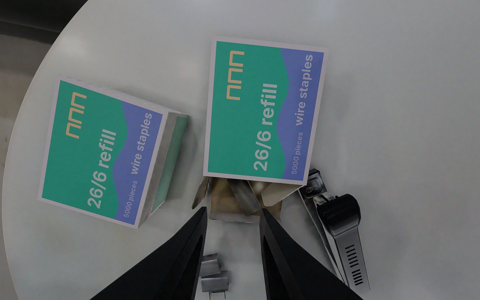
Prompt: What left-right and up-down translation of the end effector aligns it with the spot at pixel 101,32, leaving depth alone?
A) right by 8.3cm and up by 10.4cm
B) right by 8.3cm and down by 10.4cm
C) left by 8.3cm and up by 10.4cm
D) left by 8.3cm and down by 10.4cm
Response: C) left by 8.3cm and up by 10.4cm

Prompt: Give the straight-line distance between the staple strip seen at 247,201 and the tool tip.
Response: 1.5cm

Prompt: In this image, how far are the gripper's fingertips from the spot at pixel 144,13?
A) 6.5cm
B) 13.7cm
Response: B) 13.7cm

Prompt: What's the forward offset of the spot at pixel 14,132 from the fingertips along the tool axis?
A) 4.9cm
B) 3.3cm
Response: B) 3.3cm

